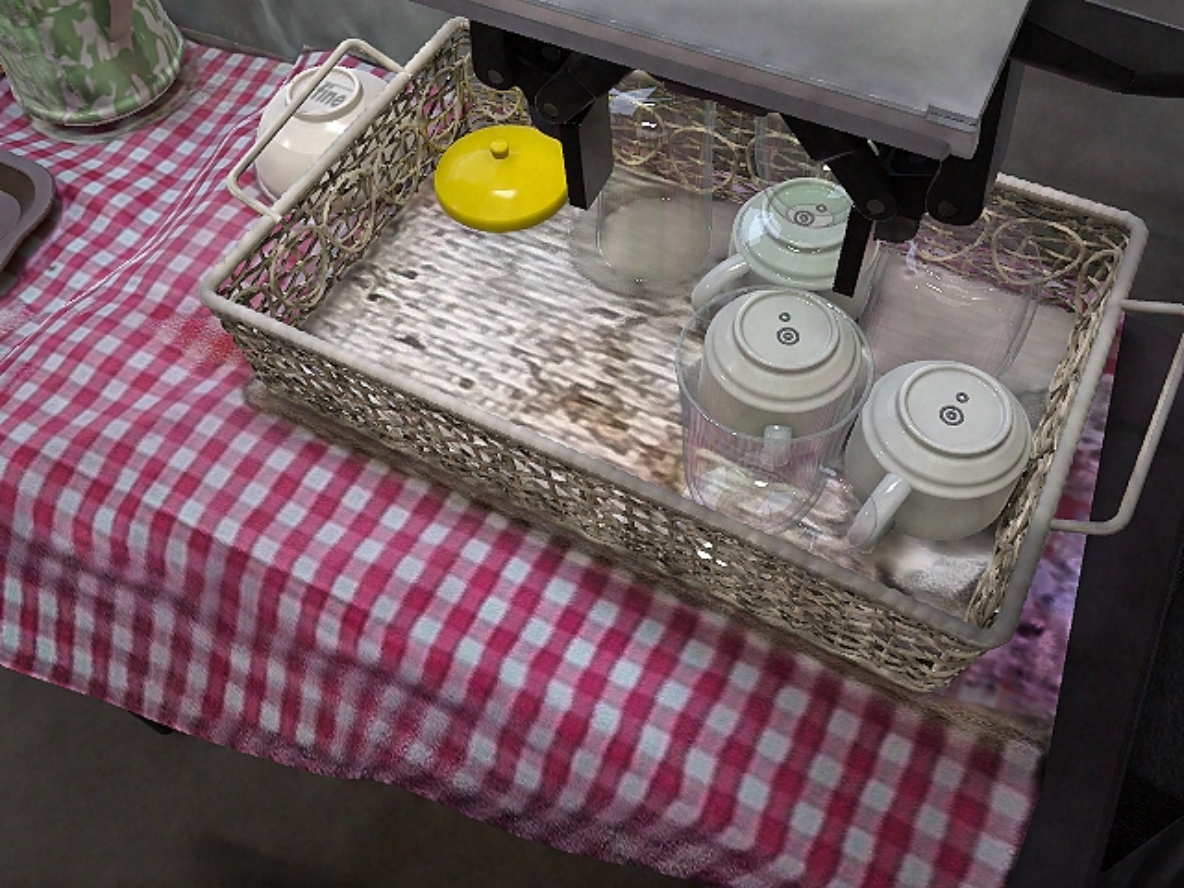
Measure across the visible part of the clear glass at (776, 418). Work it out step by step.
True size: about 6.6 cm
Opposite edges: (682, 420), (854, 418)
Apparent size = sqrt((854 - 682)^2 + (420 - 418)^2) = 172 px
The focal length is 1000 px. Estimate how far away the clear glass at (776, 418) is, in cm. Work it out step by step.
Distance from the camera = focal length * true size / apparent size = 1000 * 6.6 / 172 = 38.4 cm
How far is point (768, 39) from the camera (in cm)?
13.1
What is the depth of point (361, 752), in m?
0.494
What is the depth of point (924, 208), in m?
0.269
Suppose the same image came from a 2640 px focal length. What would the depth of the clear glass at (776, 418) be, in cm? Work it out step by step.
Distance from the camera = focal length * true size / apparent size = 2640 * 6.6 / 172 = 101.3 cm
